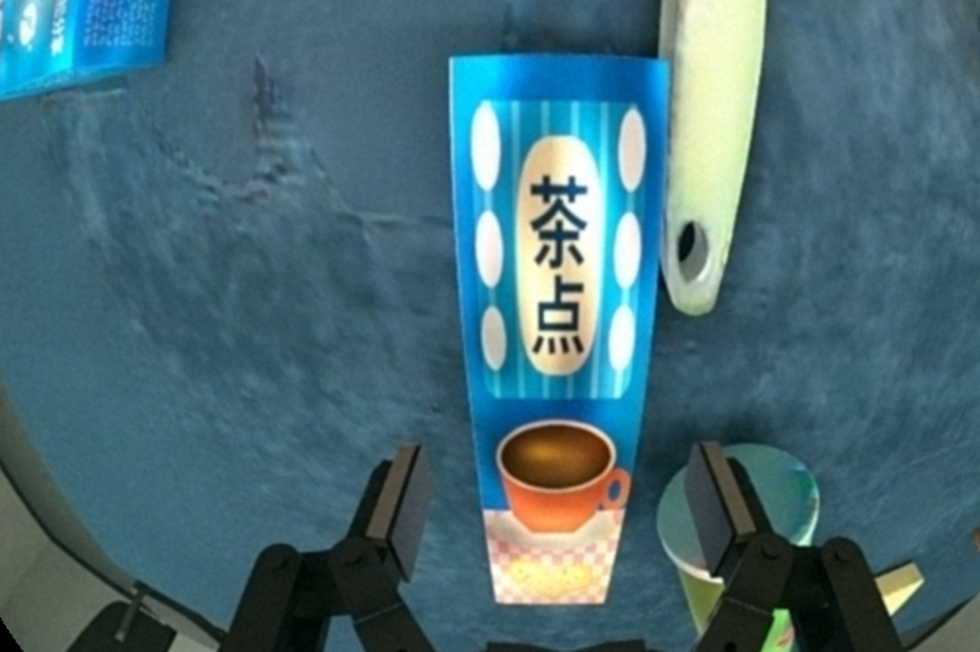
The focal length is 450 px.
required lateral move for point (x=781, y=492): right
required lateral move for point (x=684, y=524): right
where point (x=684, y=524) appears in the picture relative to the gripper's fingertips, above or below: below
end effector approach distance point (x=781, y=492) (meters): 0.01
